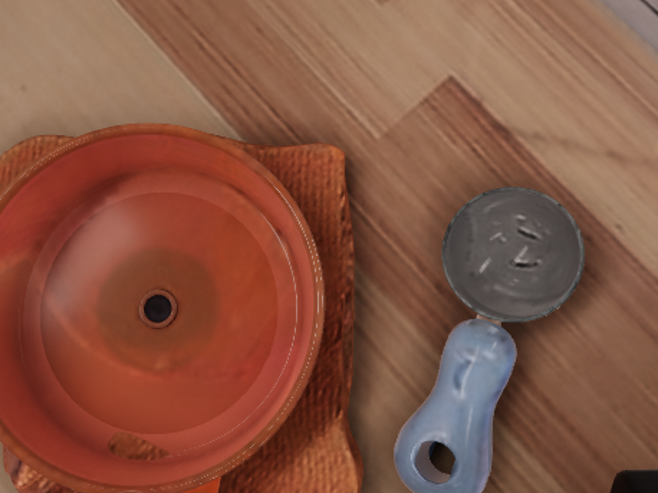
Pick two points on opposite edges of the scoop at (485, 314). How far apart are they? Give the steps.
Actual size: about 8.5 cm
Endpoints: (406, 487), (541, 192)
Size in pixels = sqrt((541 - 406)^2 + (487 - 192)^2) = 324 px
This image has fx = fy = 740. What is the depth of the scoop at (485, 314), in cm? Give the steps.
Distance = focal length * actual size / size in pixels = 740 * 8.5 / 324 = 19.4 cm
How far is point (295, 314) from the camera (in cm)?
20.1
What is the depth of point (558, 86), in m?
0.223
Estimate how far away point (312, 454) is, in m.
0.192
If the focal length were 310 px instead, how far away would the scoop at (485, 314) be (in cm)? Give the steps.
Distance = focal length * actual size / size in pixels = 310 * 8.5 / 324 = 8.1 cm
